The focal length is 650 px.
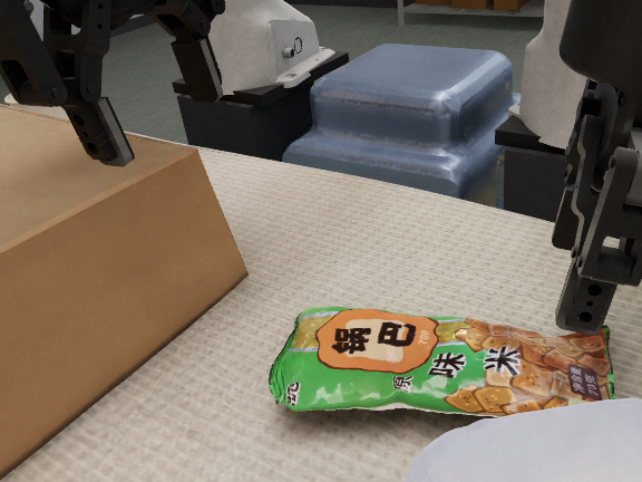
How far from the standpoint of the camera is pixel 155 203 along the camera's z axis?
430 millimetres

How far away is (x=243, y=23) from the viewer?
0.852 metres

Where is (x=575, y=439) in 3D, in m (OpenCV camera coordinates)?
(0.085, 0.066, 0.209)

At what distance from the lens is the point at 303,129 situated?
966 mm

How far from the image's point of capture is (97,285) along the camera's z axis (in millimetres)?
404

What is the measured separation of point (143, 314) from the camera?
43.5 centimetres

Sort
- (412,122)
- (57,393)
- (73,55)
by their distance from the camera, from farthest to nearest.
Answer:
(412,122)
(57,393)
(73,55)

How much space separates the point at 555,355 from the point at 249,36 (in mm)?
641

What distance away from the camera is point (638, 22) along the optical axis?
0.787ft

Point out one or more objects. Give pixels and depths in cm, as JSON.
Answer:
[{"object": "green snack bag", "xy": [368, 367], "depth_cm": 36.2}]

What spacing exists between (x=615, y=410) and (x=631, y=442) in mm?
15

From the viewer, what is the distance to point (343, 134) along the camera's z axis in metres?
0.840

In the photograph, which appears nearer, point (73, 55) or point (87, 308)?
point (73, 55)

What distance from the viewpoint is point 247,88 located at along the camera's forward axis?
0.882m

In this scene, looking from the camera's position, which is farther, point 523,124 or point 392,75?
point 392,75

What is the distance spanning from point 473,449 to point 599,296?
113 millimetres

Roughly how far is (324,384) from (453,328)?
0.278ft

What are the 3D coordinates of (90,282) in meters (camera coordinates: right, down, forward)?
(-0.136, 0.025, 0.400)
